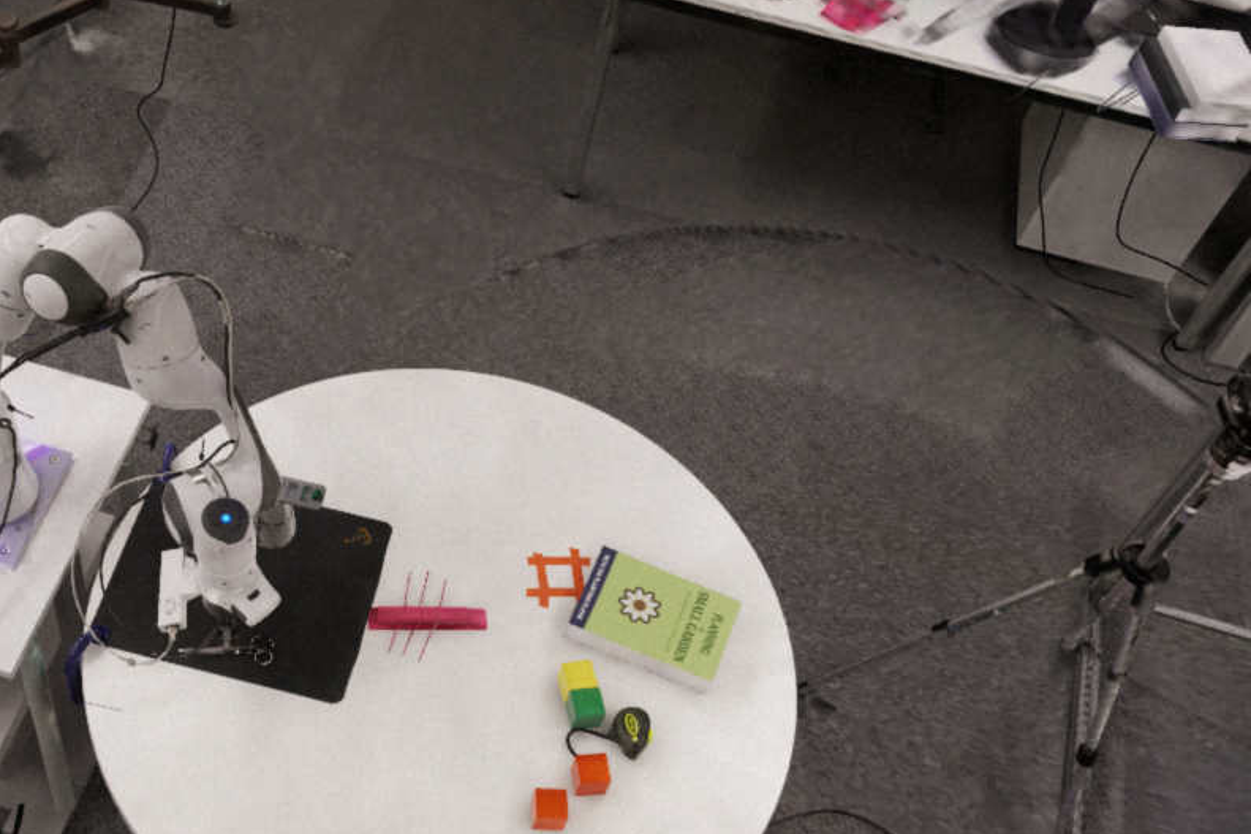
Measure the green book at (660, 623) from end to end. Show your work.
Real span ~ 25.2 cm
Edges: (583, 591), (723, 649)
Span in pixels = sqrt((723 - 583)**2 + (649 - 591)**2) = 152 px
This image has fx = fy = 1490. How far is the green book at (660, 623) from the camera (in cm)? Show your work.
Distance = focal length * real span / span in pixels = 1490 * 25.2 / 152 = 247.0 cm
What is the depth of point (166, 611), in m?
2.221
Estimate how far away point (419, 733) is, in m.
2.387
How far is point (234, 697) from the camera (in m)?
2.388
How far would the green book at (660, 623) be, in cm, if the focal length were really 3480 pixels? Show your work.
Distance = focal length * real span / span in pixels = 3480 * 25.2 / 152 = 576.9 cm
